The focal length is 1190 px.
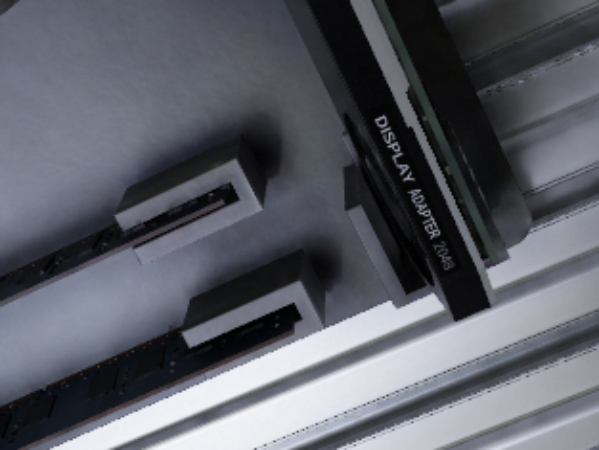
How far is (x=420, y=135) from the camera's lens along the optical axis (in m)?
0.237

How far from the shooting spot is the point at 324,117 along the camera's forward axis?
31.2 centimetres

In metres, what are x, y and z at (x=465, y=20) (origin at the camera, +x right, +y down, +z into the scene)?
(0.043, -0.053, 0.310)

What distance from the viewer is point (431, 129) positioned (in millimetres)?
238

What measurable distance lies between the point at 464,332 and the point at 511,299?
16 mm

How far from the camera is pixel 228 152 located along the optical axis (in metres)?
0.302

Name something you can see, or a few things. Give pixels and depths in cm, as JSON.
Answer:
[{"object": "graphics card", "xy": [395, 167], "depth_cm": 23.8}]

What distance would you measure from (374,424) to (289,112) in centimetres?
10.6

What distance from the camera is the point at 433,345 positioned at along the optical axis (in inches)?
13.41

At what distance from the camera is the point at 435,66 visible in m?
0.307

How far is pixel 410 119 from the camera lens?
0.236 metres

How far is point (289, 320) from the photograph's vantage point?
303mm

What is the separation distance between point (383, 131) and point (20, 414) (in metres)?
0.151

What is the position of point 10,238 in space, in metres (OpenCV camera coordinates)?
(-0.079, 0.004, 0.326)
